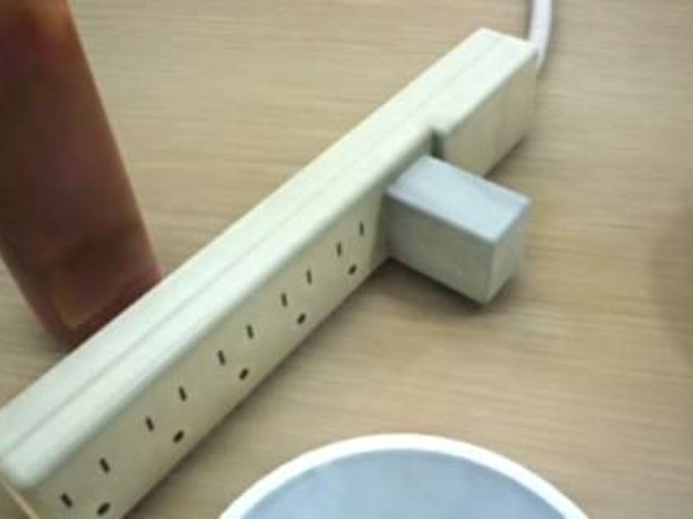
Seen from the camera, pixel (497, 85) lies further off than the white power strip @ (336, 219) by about 47mm.
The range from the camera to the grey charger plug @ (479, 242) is 242mm.
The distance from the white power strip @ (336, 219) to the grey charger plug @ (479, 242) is 49mm.
